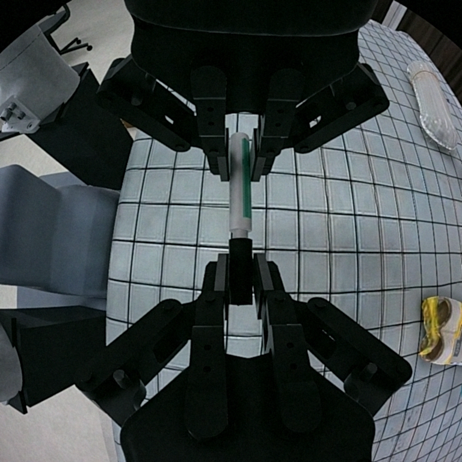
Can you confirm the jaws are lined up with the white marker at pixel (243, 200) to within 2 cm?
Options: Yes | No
No
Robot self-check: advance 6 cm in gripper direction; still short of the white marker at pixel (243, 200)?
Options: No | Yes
No
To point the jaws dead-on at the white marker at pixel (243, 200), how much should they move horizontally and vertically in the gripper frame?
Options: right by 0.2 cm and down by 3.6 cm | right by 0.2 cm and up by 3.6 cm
right by 0.2 cm and up by 3.6 cm
